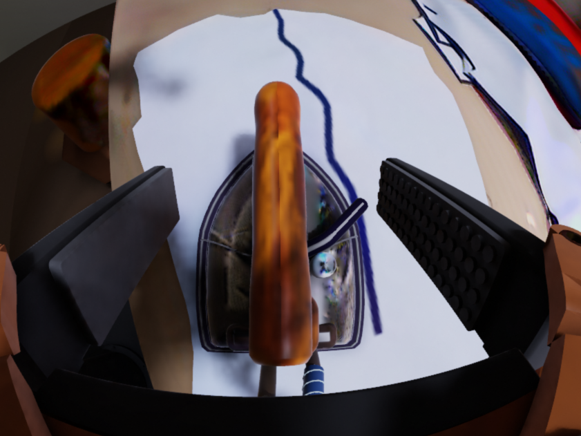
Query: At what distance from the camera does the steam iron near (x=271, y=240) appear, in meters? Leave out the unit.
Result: 0.132
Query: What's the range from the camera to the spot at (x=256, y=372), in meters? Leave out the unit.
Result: 0.225
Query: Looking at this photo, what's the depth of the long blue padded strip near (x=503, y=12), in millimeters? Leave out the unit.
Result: 359
